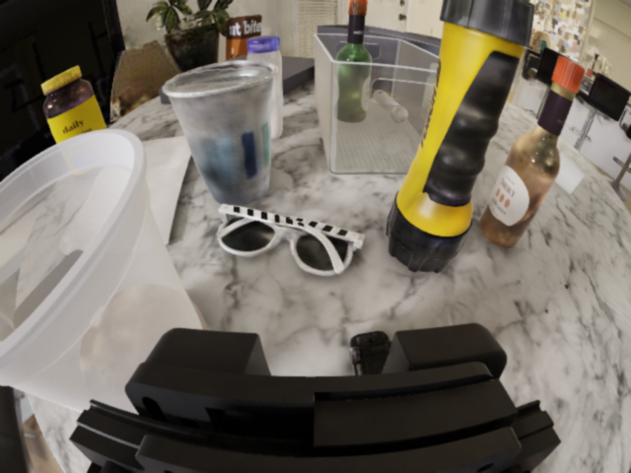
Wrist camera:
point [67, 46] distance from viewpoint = 43.6cm.
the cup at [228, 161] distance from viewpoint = 22.0cm.
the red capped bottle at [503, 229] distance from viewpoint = 21.9cm.
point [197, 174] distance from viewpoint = 30.7cm.
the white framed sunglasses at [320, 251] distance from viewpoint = 22.5cm.
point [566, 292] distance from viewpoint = 19.5cm.
